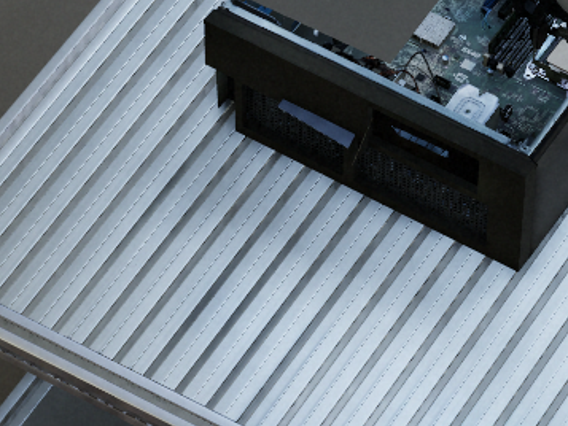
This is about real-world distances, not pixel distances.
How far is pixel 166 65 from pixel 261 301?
0.358m

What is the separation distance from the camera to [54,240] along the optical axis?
14.047ft

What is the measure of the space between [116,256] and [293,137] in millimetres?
246

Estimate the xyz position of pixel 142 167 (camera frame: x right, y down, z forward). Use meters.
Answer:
(-0.161, -0.052, 4.353)

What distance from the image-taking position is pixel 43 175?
4.339 m

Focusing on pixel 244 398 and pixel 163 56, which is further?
pixel 163 56

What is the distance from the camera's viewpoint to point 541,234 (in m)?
4.266

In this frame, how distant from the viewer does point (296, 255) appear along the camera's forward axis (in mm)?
4269

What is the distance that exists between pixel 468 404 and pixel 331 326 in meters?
0.179

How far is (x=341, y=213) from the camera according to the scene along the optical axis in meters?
4.305

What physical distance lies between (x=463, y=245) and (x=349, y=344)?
188mm

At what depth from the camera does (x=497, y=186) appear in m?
4.158

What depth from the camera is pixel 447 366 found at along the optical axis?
13.699 ft

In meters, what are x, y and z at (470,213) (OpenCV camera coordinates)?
(0.207, 0.001, 4.240)

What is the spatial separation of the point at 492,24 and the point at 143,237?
0.498 m

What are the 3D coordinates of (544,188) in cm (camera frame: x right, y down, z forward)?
(28.7, -2.7, 419.8)

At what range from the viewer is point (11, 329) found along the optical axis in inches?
165.83

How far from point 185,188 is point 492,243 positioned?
359 mm

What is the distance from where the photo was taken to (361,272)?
4254mm
